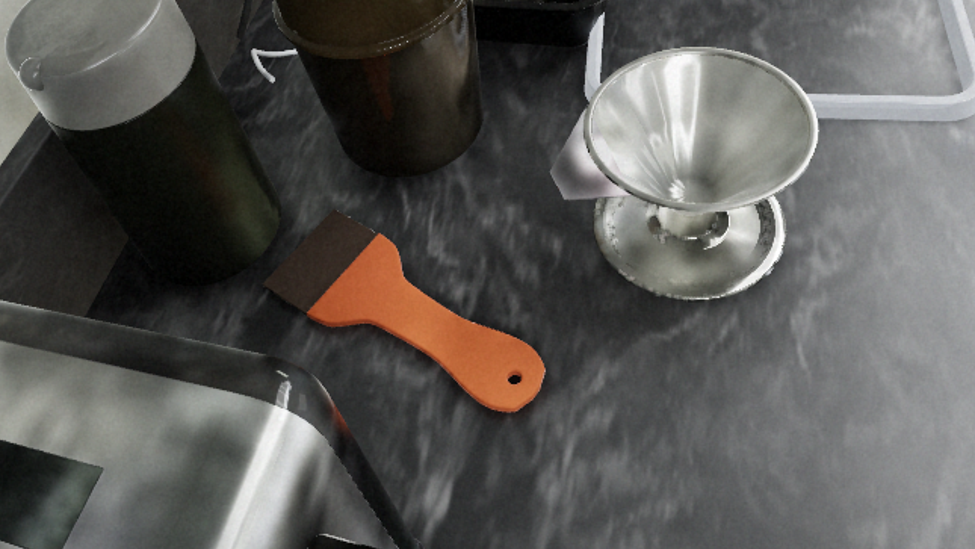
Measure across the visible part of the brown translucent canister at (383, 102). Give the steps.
True size: about 9.5 cm
Endpoints: (328, 118), (480, 75)
Apparent size = sqrt((480 - 328)^2 + (118 - 75)^2) = 158 px
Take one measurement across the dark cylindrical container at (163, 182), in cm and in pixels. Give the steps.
True size: about 8.6 cm
Endpoints: (110, 211), (249, 138)
Apparent size = sqrt((249 - 110)^2 + (211 - 138)^2) = 157 px
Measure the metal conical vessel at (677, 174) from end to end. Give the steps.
True size: about 13.0 cm
Endpoints: (640, 288), (720, 48)
Apparent size = sqrt((720 - 640)^2 + (288 - 48)^2) = 253 px
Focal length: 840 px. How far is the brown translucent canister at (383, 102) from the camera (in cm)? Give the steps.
Distance from the camera = focal length * true size / apparent size = 840 * 9.5 / 158 = 50.5 cm
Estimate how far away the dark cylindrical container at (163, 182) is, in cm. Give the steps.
Distance from the camera = focal length * true size / apparent size = 840 * 8.6 / 157 = 46.0 cm
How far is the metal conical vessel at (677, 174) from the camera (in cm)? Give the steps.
Distance from the camera = focal length * true size / apparent size = 840 * 13.0 / 253 = 43.2 cm
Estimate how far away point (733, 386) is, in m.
0.404
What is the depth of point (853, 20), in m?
0.534
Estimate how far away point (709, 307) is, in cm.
43.2
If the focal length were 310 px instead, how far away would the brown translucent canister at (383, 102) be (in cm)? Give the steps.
Distance from the camera = focal length * true size / apparent size = 310 * 9.5 / 158 = 18.6 cm
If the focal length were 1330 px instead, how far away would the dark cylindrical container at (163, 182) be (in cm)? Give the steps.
Distance from the camera = focal length * true size / apparent size = 1330 * 8.6 / 157 = 72.9 cm
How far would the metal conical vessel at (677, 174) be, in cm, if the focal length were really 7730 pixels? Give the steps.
Distance from the camera = focal length * true size / apparent size = 7730 * 13.0 / 253 = 397.2 cm
